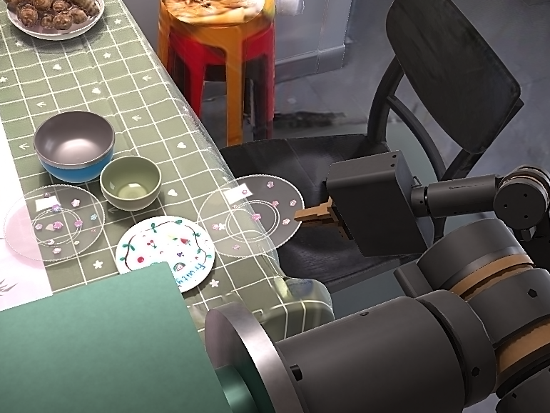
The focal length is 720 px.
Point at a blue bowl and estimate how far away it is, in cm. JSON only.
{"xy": [58, 145], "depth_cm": 115.5}
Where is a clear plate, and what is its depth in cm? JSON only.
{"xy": [262, 204], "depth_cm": 97.7}
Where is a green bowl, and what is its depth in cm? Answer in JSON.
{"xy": [136, 176], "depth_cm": 113.4}
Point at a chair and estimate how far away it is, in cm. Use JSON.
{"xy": [439, 65], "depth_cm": 137.5}
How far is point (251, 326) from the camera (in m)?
0.433
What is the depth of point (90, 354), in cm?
39.5
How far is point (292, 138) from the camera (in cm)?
167.3
